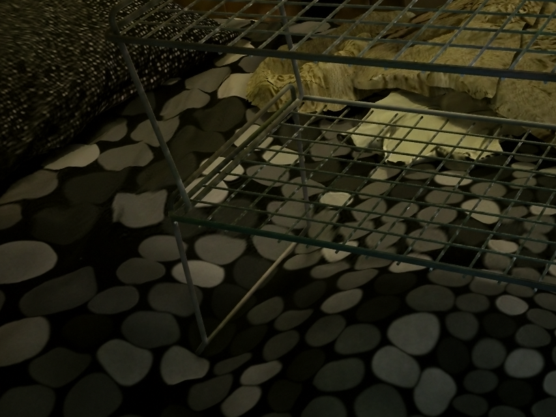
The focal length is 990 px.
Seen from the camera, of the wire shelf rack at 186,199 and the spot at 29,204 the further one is the spot at 29,204.
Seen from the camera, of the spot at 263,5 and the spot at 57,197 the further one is the spot at 263,5.
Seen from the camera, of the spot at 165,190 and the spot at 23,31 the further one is the spot at 23,31.
